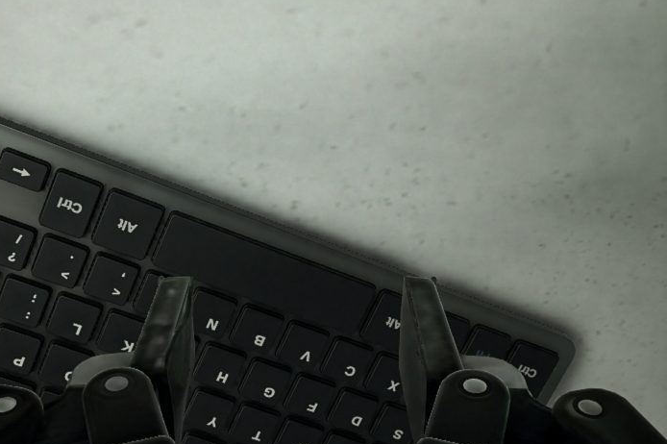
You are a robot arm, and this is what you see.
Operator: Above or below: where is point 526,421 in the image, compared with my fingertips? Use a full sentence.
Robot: Point 526,421 appears below the fingertips in the image.
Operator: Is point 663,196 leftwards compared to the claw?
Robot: Nope.
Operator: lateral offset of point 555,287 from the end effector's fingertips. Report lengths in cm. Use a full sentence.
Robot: The off-center distance of point 555,287 from the gripper centerline is 10.0 cm to the right.
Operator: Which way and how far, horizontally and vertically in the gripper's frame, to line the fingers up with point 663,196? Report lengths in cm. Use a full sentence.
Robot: To line the gripper up with point 663,196 in its own frame, it should move 13.6 cm to the right and 2.0 cm down.
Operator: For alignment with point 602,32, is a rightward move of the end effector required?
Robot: Yep.
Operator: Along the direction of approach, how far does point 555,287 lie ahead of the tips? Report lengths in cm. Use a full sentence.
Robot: Ignoring sideways offset, point 555,287 is ahead of the fingertips along the gripper's pointing direction by 11.5 cm.
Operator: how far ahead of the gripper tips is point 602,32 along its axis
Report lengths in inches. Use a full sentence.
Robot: Along the gripper's pointing direction, point 602,32 lies ahead of the fingertips by 4.5 in.
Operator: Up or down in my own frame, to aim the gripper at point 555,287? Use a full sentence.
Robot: To aim directly at point 555,287, the end effector must shift, in its own frame, down.
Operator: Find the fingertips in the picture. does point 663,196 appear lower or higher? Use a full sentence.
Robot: In the picture, point 663,196 appears higher than the fingertips.
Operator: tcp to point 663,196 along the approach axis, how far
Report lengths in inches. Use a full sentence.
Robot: The fingertips would draw even with point 663,196 after a forward move of 4.6 in.
